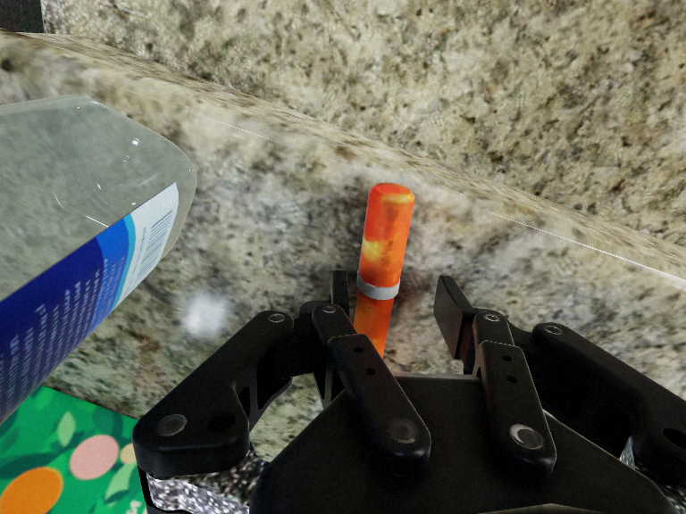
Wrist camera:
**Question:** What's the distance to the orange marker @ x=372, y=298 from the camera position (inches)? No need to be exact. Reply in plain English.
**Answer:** Its depth is about 6 inches.

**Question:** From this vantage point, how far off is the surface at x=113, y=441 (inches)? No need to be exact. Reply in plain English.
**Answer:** It's roughly 9 inches from the lens.

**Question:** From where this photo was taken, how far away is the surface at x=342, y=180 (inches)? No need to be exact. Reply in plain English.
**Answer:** Roughly 6 inches from the viewpoint.

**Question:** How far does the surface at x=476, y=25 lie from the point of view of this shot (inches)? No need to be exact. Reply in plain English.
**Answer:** 8 inches from the camera.

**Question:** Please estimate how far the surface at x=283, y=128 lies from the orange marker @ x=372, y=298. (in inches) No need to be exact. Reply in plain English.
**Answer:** Approximately 3 inches.

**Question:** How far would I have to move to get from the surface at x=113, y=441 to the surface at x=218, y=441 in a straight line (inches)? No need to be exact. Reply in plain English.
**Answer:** Close to 9 inches.

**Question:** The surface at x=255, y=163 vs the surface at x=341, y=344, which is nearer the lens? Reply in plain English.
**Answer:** The nearer one is the surface at x=341, y=344.

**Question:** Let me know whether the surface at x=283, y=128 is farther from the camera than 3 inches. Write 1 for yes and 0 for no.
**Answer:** 1

